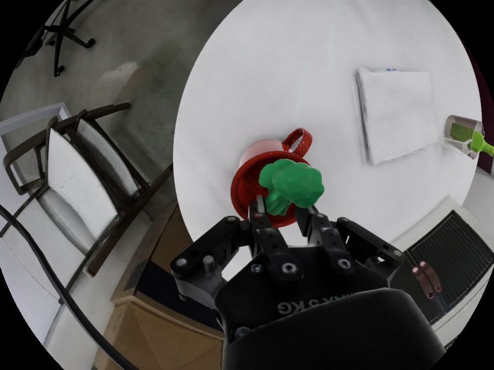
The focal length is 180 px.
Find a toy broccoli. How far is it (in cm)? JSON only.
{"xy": [302, 182], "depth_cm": 12.5}
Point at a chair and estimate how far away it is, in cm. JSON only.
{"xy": [88, 199], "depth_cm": 52.0}
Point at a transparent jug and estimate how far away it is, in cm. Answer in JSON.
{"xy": [445, 141], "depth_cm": 18.5}
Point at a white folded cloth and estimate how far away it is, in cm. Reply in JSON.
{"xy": [406, 97], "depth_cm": 17.4}
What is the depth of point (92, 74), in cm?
71.8
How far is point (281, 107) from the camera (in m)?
0.214
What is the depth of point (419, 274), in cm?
22.6
